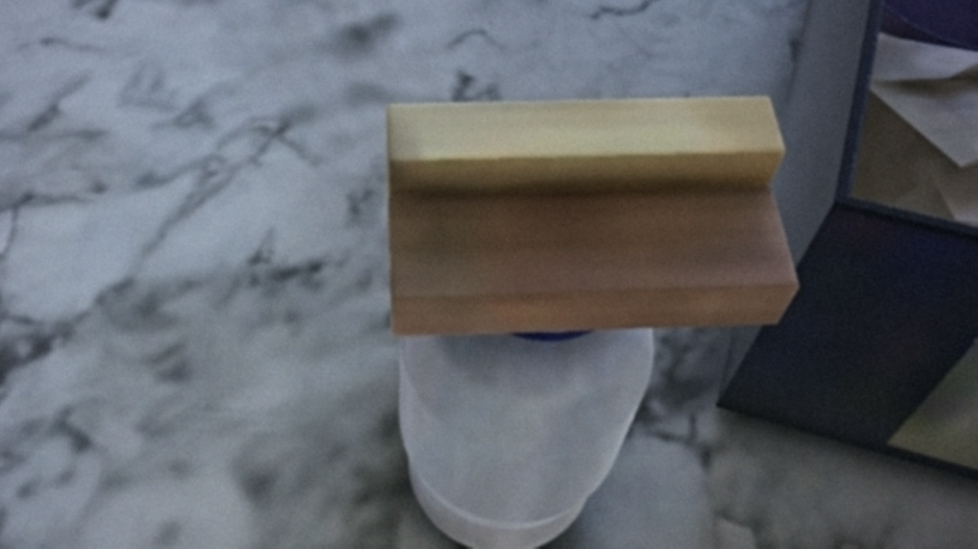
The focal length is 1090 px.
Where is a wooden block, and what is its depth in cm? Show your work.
Position in the image: (486, 148)
Edges: (386, 151), (781, 138)
Apparent size = √((781 - 386)² + (151 - 138)²) = 395 px
True size ≈ 7.6 cm
Distance = focal length × true size / apparent size = 1090 × 7.6 / 395 = 21.0 cm
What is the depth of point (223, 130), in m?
0.41
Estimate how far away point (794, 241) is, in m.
0.30
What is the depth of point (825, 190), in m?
0.27
